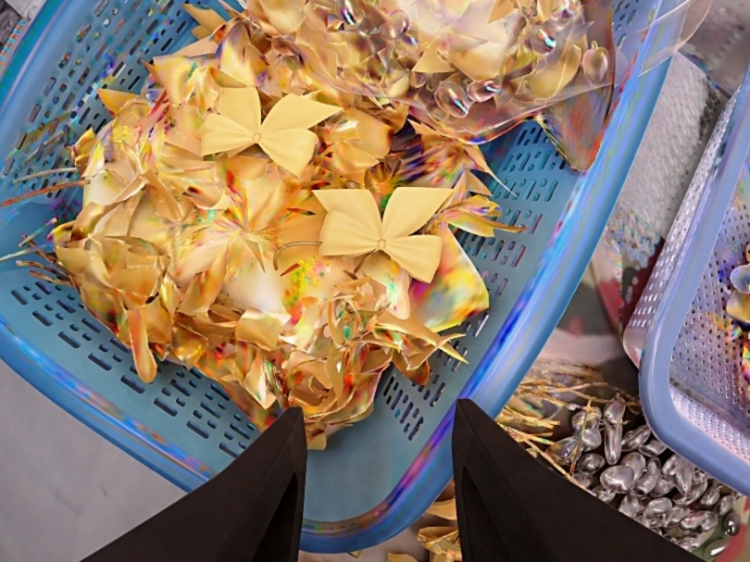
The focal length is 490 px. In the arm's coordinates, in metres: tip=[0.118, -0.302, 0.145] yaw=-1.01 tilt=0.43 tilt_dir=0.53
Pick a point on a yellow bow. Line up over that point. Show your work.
Yellow bow: pixel (244, 115)
Spot straight below the gripper: (376, 372)
Gap right in the image ≈ -0.043 m
Gap up in the image ≈ 0.085 m
Image right, in the arm's axes = (cos(yaw), sin(yaw)) = (cos(-1.01), sin(-1.01)) = (0.532, -0.847)
Image up, in the arm's axes = (-sin(yaw), cos(yaw)) = (0.847, 0.532)
Move = gap right × image right + gap up × image up = -0.043 × (0.532, -0.847) + 0.085 × (0.847, 0.532) = (0.049, 0.082) m
New position = tip + move = (0.118, -0.302) + (0.049, 0.082) = (0.167, -0.220) m
Distance to move = √(0.049² + 0.082²) = 0.096 m
Already lined up (within 0.02 m)? 0.096 ≥ 0.02, so no
